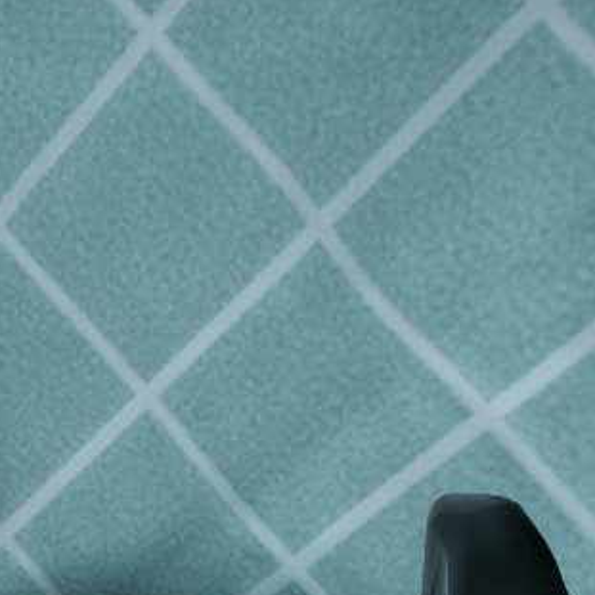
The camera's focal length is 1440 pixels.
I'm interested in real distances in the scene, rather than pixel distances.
Tell me how far it is between the spot at pixel [525, 454] and the spot at pixel [293, 196]. A rough figure will do. Answer: 0.05m
Depth estimate for the spot at pixel [435, 297], please. A rough figure will do. Answer: 0.21m
Say the depth of the spot at pixel [395, 282]. A rough figure will do. Answer: 0.21m
Tell me the distance from the viewpoint to the spot at pixel [525, 454]. A rough figure will do. Answer: 0.22m
Work out how far the spot at pixel [155, 125] is from the camera's viewpoint. A rough figure will do. Answer: 0.22m
Tell me the distance from the viewpoint to the spot at pixel [293, 196]. A rough figure will do. Answer: 0.22m
What distance separates the spot at pixel [364, 301] from the camera? A rough figure will do. Answer: 0.22m
How far is the spot at pixel [69, 115] from where the picture was taken? A rough figure will do. Answer: 0.23m
